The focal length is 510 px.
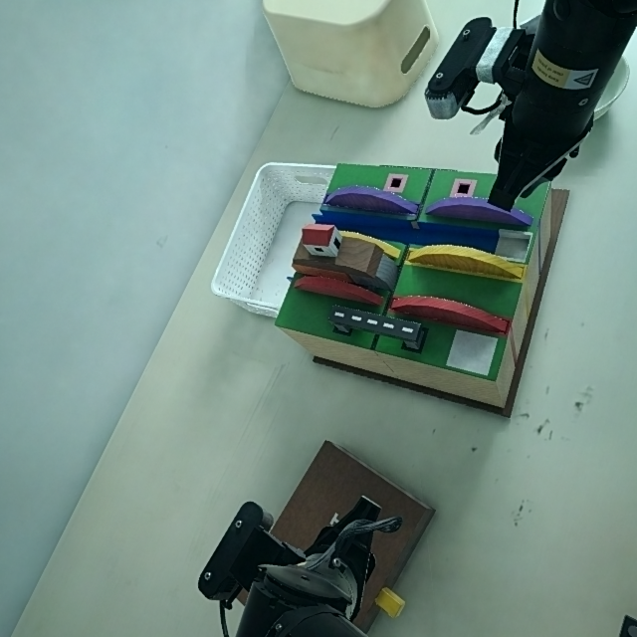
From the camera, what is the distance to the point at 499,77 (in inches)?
14.59

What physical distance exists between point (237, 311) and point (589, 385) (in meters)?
0.488

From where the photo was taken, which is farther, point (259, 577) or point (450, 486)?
point (450, 486)

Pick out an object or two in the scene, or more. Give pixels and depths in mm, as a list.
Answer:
- yellow slab (474,263): 509 mm
- white basket (280,245): 796 mm
- brown block (350,248): 532 mm
- straight bridge (347,318): 531 mm
- hut (323,241): 515 mm
- red slab (412,303): 512 mm

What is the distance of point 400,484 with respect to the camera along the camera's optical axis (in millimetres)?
600

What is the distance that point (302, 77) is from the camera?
2.853ft

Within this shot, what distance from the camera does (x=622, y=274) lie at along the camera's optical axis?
1.938 feet

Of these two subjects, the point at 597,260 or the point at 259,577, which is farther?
the point at 597,260

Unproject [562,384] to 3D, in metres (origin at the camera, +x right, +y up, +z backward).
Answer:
(0.275, -0.074, -0.572)

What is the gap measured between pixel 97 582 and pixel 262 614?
0.554 m

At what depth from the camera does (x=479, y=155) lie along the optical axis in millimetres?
721

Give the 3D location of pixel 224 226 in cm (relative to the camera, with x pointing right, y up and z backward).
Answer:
(-15.9, 15.6, -86.2)

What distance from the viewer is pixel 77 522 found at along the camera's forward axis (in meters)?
0.758

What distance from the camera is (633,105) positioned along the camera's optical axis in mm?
661

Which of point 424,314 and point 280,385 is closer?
point 424,314

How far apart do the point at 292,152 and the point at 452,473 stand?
57.3cm

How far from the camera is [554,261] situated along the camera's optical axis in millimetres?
626

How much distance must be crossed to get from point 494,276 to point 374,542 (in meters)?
0.303
